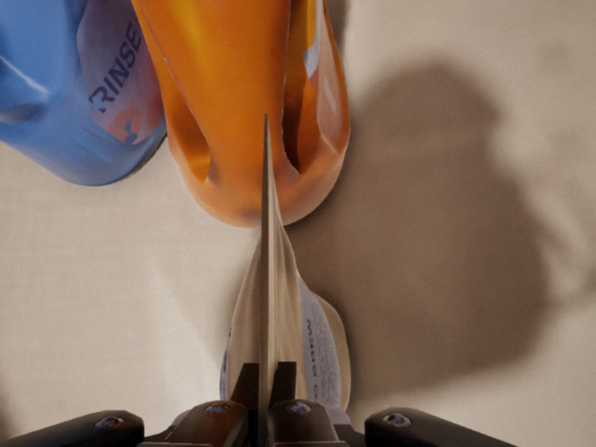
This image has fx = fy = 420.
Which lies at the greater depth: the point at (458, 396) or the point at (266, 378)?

The point at (458, 396)

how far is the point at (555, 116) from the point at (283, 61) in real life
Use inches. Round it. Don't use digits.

Eleven inches

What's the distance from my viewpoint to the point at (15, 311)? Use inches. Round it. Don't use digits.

Thirteen inches

